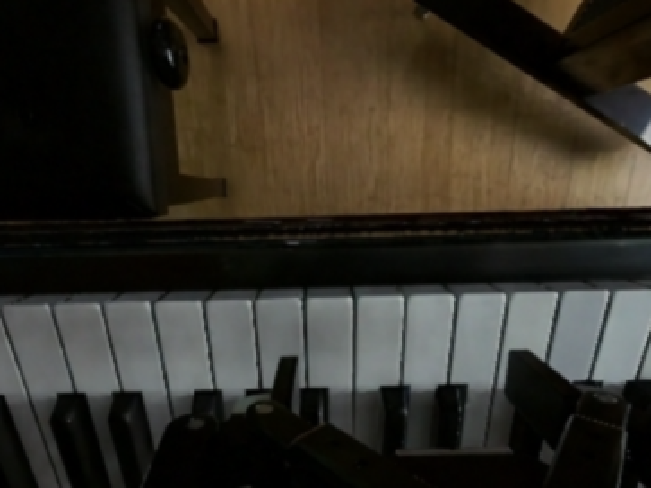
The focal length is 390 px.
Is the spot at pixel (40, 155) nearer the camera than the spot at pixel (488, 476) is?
no

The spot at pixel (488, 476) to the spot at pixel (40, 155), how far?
0.497m

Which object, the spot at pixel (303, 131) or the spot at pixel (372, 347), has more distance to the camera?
the spot at pixel (303, 131)

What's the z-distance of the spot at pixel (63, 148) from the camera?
0.420m

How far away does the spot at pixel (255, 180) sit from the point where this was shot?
0.916m

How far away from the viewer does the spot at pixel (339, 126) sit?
0.905m

